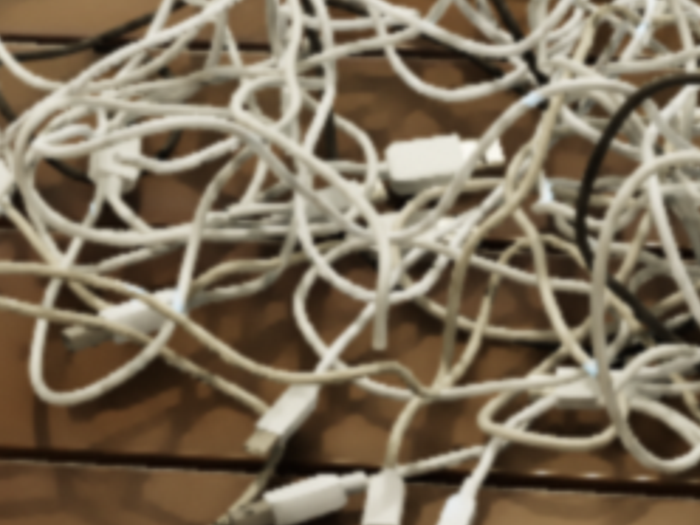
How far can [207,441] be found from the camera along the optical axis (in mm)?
570

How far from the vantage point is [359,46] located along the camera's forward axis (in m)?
0.608

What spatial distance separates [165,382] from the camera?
0.587 m

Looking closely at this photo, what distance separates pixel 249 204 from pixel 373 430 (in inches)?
3.04

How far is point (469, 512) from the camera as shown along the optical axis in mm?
530

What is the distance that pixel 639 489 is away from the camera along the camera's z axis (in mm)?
550

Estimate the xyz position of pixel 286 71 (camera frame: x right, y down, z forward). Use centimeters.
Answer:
(-1.6, -4.7, 59.2)

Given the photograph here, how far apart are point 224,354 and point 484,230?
0.075m

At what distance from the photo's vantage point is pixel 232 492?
1.827 ft

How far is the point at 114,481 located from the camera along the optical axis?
0.563m

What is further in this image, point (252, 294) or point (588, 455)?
point (252, 294)

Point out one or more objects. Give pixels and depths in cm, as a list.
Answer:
- white charging cable [650,43]: 65.7 cm

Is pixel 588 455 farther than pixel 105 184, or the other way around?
pixel 105 184

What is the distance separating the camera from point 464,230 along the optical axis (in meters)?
0.600

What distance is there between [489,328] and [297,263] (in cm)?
5.9

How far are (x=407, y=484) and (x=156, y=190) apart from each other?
5.24 inches

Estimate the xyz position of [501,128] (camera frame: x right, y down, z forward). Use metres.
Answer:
(0.035, -0.031, 0.548)
